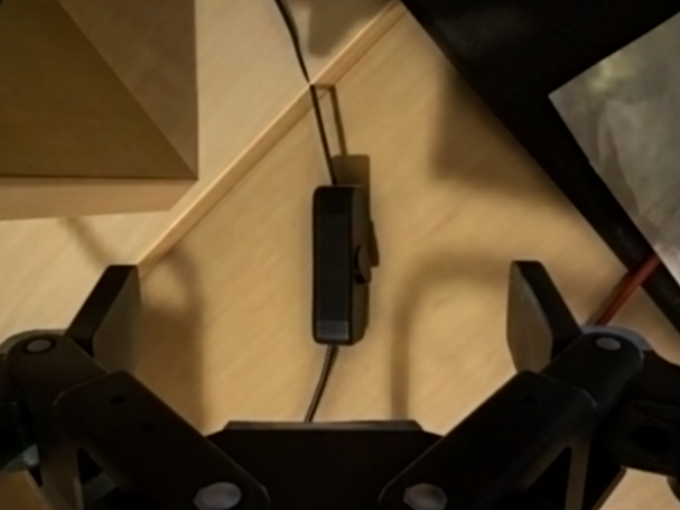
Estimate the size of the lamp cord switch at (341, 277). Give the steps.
Real span ~ 5.8 cm
Edge pixels: (341, 184), (341, 346)
Span in the image = 346 - 184 = 162 px
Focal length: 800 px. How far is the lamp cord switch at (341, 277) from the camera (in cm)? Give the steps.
Depth = focal length * real span / span in the image = 800 * 5.8 / 162 = 28.6 cm
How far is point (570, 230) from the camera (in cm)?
27.6
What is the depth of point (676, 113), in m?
0.25
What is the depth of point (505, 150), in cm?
28.2
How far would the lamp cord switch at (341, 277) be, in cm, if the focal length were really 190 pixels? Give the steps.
Depth = focal length * real span / span in the image = 190 * 5.8 / 162 = 6.8 cm
